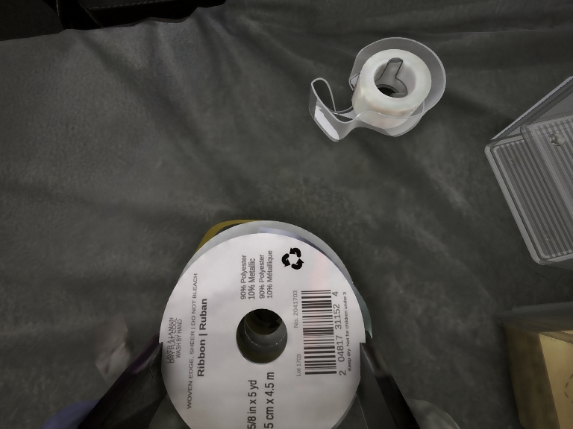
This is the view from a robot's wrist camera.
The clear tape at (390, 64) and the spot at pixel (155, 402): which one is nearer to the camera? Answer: the spot at pixel (155, 402)
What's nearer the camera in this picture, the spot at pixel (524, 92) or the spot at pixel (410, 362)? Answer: the spot at pixel (410, 362)
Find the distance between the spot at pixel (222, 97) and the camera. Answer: 6.2 in
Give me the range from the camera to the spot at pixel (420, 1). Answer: 6.0 in
